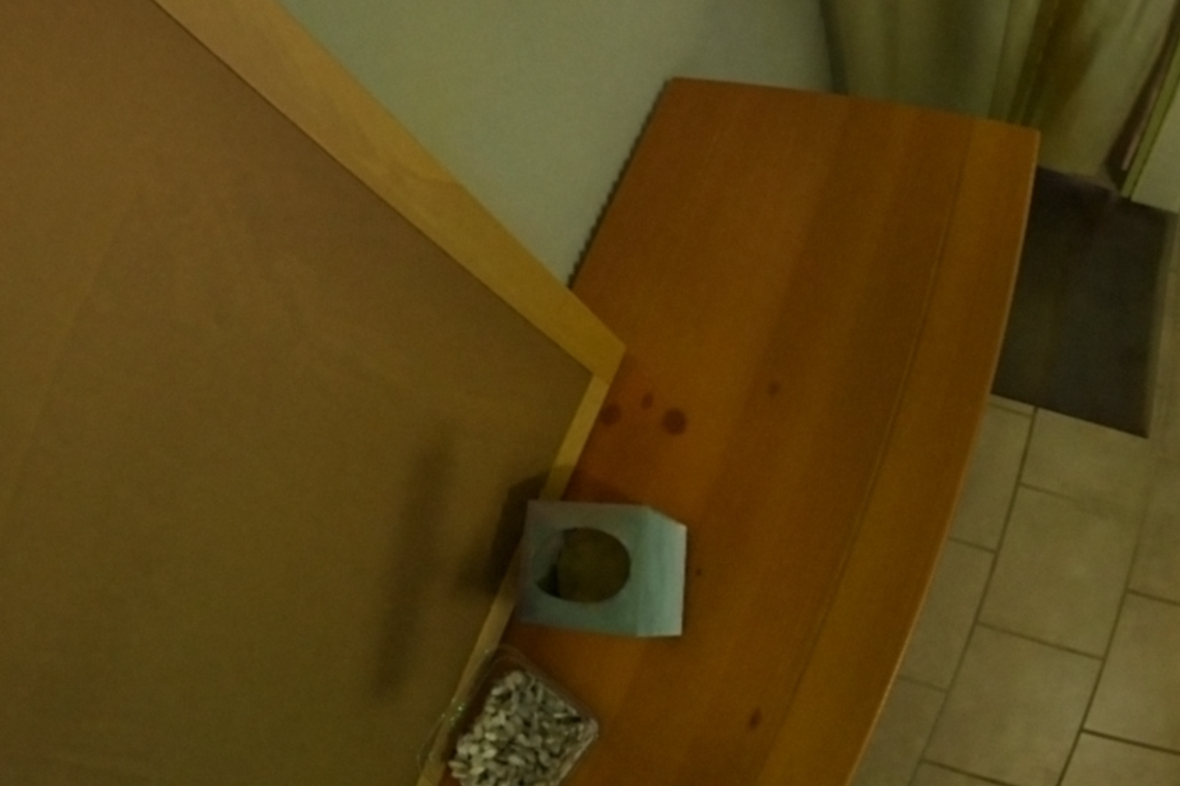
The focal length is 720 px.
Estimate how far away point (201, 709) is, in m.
0.398
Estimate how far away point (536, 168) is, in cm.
76.0
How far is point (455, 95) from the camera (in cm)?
61.6
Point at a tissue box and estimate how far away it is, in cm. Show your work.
Position in the image: (595, 542)
Endpoints: (597, 632), (605, 504)
Apparent size = sqrt((605 - 597)^2 + (632 - 504)^2) = 128 px
Real size ≈ 11.0 cm
Distance = focal length * real size / apparent size = 720 * 11.0 / 128 = 61.9 cm
